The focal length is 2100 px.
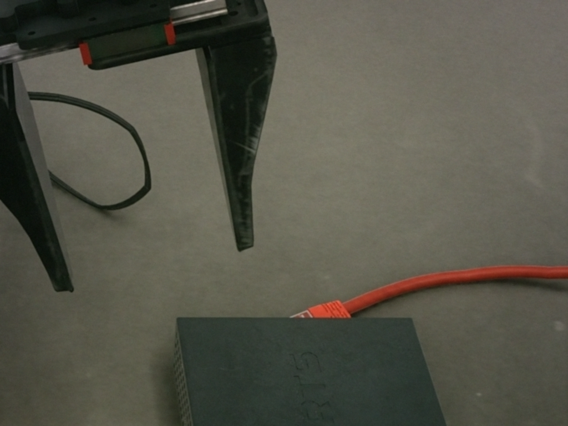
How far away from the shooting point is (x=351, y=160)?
1047mm

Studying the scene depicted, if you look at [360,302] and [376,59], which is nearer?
[360,302]

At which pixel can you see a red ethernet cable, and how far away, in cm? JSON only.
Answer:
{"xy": [444, 280], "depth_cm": 95.2}

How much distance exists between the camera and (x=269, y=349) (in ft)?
2.797

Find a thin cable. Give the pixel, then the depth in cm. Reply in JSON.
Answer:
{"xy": [147, 186], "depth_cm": 95.2}

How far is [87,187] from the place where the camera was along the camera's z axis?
100.0cm

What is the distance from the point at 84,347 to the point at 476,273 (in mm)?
187

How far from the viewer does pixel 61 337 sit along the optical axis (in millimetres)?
893

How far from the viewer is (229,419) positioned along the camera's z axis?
2.656ft

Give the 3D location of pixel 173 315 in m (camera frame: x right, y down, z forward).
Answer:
(-0.048, 0.045, 0.915)

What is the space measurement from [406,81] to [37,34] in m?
0.477

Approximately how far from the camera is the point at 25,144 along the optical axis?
2.259 ft

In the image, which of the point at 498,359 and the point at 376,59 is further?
the point at 376,59

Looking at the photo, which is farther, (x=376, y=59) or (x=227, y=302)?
(x=376, y=59)

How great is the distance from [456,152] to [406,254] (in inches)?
4.17

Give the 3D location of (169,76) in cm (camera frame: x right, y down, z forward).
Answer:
(-6.0, -7.2, 110.6)

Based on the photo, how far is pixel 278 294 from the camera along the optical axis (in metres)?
0.937

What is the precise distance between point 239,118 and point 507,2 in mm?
556

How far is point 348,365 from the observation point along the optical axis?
2.782ft
